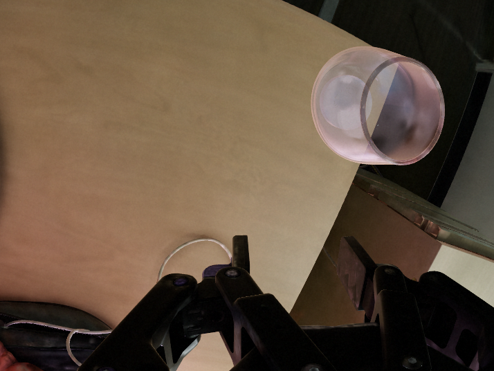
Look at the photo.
To line the gripper up with the clear glass, it should move 0.119 m to the right and 0.075 m up.
From the fingertips, the distance to the spot at pixel (263,68) comes to 0.182 m.
Distance from the fingertips to the spot at pixel (132,278): 0.218 m.
For the fingertips to be even with the clear glass, the arm must advance 0.143 m.
